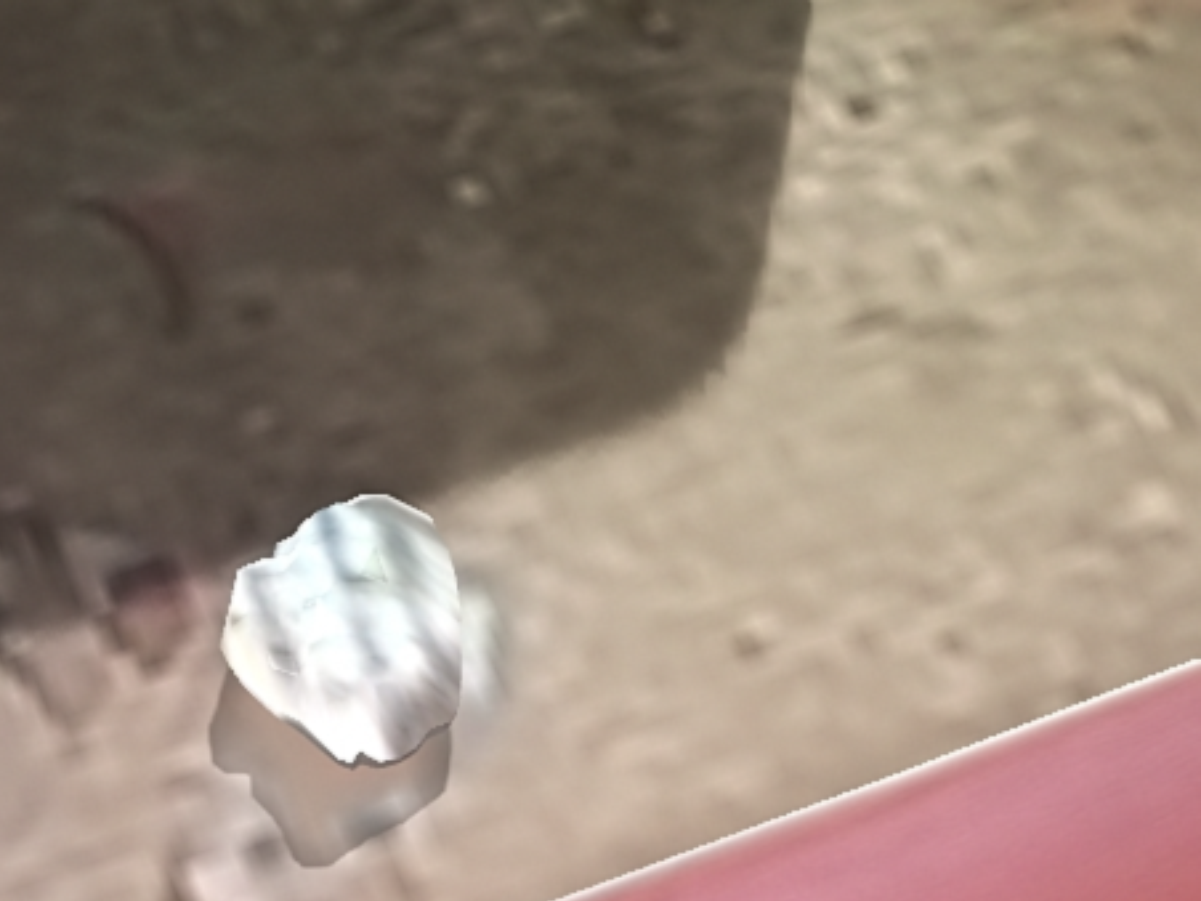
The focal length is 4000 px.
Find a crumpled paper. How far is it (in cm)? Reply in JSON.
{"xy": [391, 668], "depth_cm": 115.2}
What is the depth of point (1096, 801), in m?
1.108
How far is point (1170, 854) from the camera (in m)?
1.096
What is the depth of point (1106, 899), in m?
1.088
